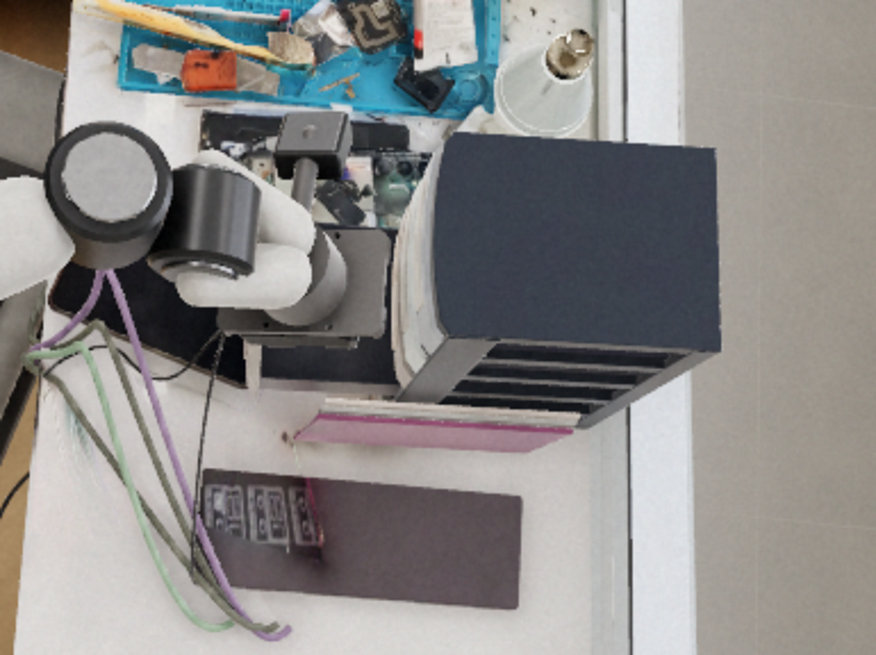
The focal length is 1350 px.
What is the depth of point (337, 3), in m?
1.10
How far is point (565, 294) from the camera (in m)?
0.79
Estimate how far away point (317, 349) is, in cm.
97.5
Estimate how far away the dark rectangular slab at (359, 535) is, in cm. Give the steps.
Real span ~ 8.5 cm
Edge pixels: (354, 597), (364, 482)
Apparent span = sqrt((364 - 354)**2 + (597 - 482)**2) = 115 px
Distance = focal length * real span / apparent span = 1350 * 8.5 / 115 = 99.8 cm
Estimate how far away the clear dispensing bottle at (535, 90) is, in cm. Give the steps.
Real span ~ 7.7 cm
Edge pixels: (494, 90), (591, 90)
Apparent span = 591 - 494 = 97 px
Distance = focal length * real span / apparent span = 1350 * 7.7 / 97 = 107.2 cm
